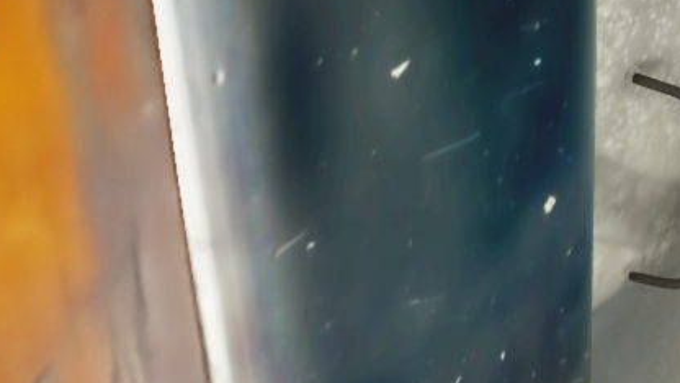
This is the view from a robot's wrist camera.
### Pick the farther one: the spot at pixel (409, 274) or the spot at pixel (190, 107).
the spot at pixel (409, 274)

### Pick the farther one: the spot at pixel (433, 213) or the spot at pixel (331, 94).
the spot at pixel (433, 213)

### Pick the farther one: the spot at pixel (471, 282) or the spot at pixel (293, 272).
the spot at pixel (471, 282)

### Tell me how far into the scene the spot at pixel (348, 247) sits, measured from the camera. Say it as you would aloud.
six hundred eighty-four millimetres

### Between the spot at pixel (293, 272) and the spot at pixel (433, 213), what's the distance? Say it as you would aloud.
one hundred thirty-two millimetres

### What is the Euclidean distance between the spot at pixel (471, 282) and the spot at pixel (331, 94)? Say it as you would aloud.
two hundred thirty-four millimetres

